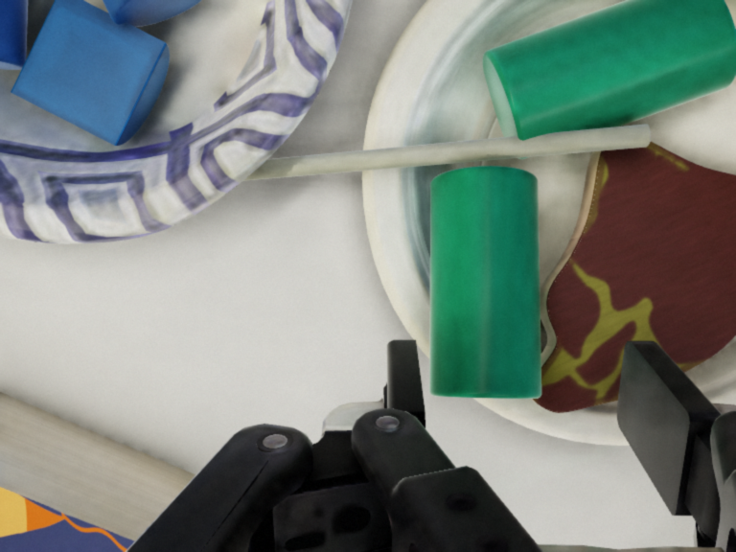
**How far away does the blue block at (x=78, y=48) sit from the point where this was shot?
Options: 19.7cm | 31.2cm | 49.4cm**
19.7cm

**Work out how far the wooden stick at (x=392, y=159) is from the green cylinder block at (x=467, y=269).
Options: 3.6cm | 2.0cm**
3.6cm

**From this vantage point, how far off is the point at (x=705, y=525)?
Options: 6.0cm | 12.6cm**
12.6cm

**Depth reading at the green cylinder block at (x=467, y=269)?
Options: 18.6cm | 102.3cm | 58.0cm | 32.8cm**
18.6cm

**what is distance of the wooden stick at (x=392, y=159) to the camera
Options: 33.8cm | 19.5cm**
19.5cm

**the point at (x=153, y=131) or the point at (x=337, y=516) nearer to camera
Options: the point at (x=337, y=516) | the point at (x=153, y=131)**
the point at (x=337, y=516)

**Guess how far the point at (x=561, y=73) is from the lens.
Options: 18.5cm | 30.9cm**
18.5cm

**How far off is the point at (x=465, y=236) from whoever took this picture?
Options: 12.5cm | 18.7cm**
18.7cm

